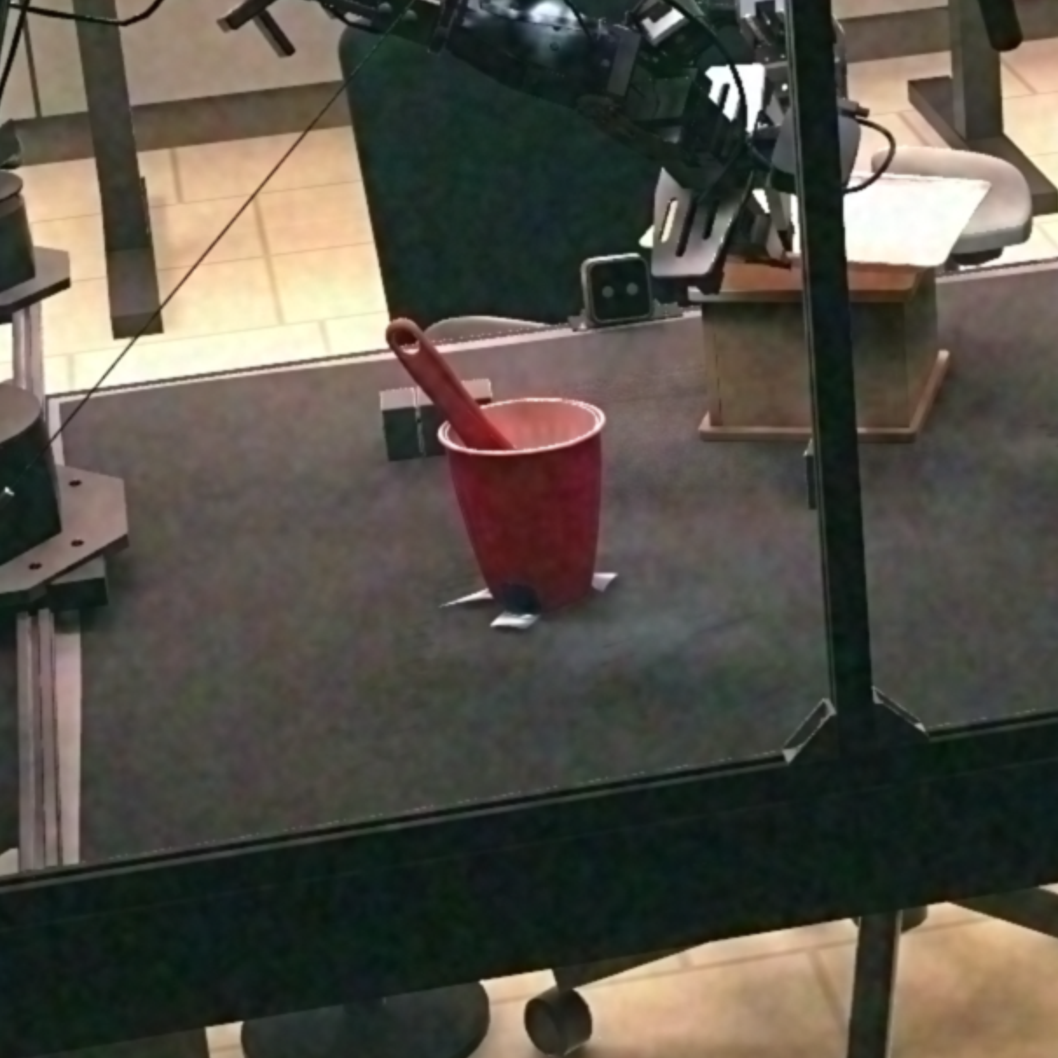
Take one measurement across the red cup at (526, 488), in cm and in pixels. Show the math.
True size ≈ 13.5 cm
Edge pixels: (521, 399), (535, 621)
Size in the image = √((535 - 521)² + (621 - 399)²) = 222 px
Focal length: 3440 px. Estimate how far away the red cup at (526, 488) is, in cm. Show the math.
Distance = focal length · true size / size in the image = 3440 · 13.5 / 222 = 209.2 cm
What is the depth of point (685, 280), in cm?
208.4
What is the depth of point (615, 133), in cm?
203.8
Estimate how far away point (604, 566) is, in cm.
209.8
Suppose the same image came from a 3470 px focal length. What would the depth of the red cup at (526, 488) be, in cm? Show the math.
Distance = focal length · true size / size in the image = 3470 · 13.5 / 222 = 211.0 cm
